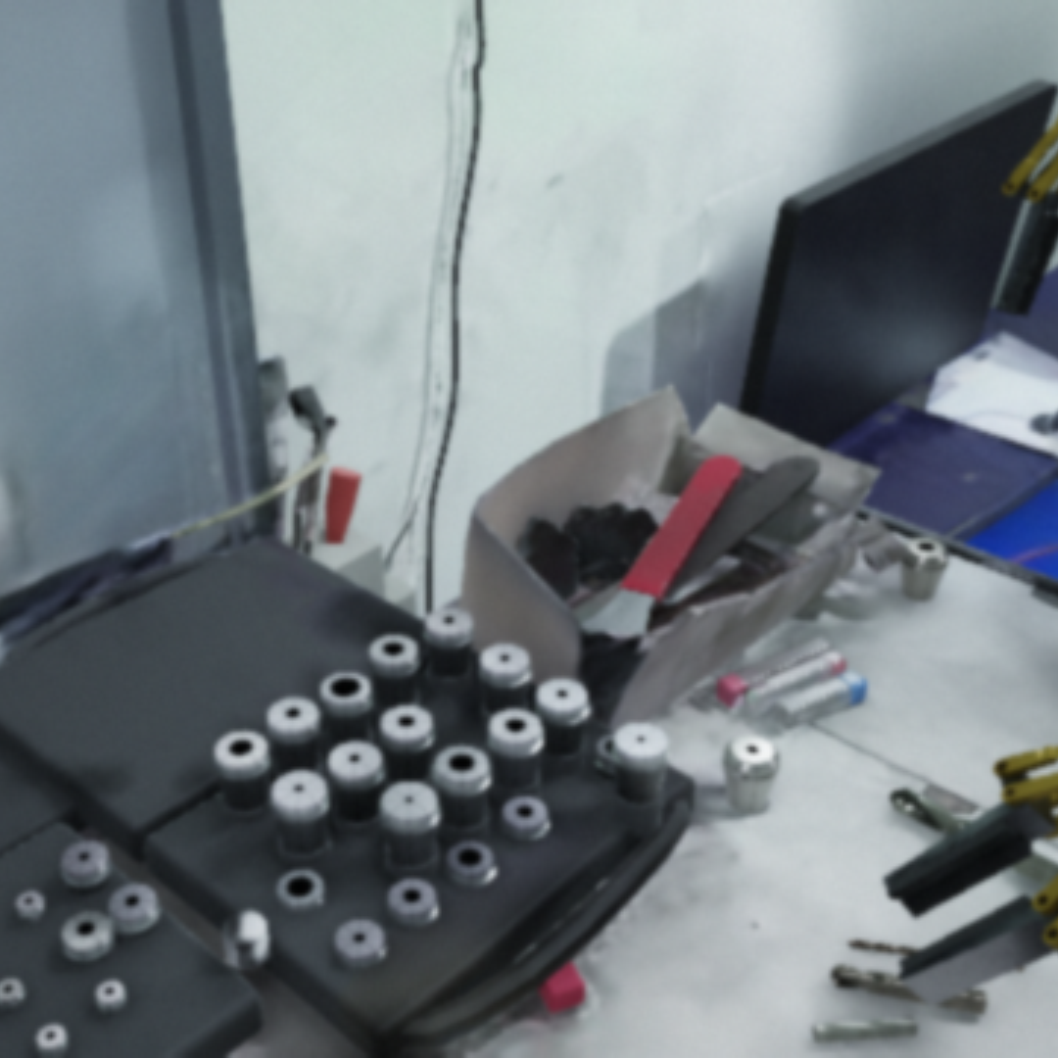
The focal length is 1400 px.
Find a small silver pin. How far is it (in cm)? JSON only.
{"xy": [894, 1030], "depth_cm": 66.6}
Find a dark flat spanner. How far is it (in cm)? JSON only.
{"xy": [733, 527], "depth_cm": 97.5}
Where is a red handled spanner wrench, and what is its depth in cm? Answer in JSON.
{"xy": [697, 512], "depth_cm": 98.2}
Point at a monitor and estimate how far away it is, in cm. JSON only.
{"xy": [833, 321], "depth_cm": 161.9}
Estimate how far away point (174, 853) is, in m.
0.746
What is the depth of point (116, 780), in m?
0.795
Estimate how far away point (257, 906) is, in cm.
71.2
